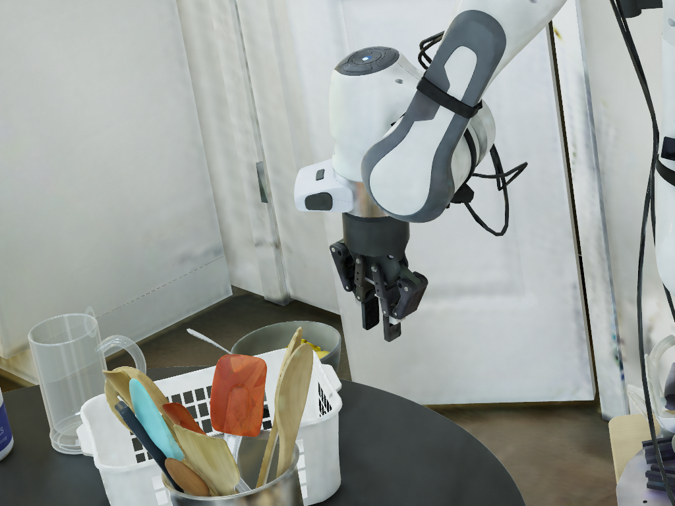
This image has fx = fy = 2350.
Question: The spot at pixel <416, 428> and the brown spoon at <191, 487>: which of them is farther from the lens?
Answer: The spot at pixel <416, 428>.

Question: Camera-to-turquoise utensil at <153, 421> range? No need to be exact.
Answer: 2.4 metres.

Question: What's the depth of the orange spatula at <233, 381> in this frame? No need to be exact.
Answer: 2.5 metres.

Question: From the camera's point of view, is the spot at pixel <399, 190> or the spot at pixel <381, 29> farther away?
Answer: The spot at pixel <381, 29>.

